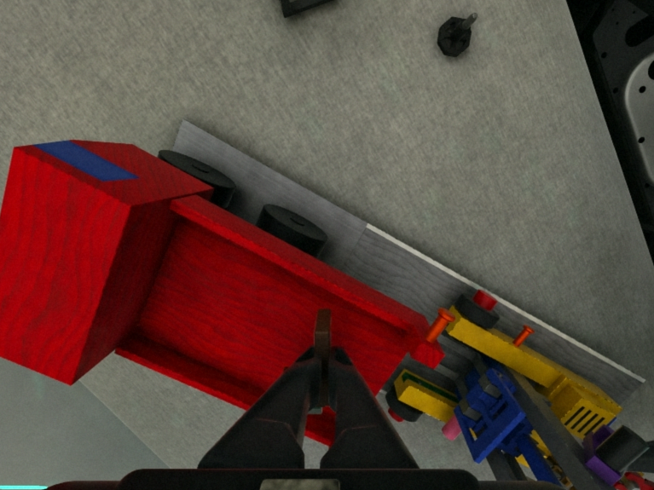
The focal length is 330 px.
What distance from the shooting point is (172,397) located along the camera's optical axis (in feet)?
0.963

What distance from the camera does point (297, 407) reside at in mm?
84

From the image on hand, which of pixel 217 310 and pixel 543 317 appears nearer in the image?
pixel 217 310

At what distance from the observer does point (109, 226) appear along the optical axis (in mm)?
112

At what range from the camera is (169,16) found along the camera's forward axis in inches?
8.54

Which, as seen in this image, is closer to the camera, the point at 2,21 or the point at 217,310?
the point at 217,310

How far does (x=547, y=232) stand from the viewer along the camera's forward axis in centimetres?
24.2

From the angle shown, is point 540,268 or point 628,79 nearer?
point 540,268

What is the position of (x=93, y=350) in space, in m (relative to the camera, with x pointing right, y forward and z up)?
(-0.094, 0.133, -0.044)

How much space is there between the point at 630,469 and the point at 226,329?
256 millimetres

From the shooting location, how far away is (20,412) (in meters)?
0.406

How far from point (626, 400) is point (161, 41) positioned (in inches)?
18.33

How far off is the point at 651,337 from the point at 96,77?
0.476 m

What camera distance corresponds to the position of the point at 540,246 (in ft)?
0.799

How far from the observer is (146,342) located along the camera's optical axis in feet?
0.532

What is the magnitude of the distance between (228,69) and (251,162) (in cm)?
5.8

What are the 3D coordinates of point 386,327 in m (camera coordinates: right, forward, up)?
(0.030, 0.157, -0.042)

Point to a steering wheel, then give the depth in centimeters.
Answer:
(460, 33), 20.5 centimeters
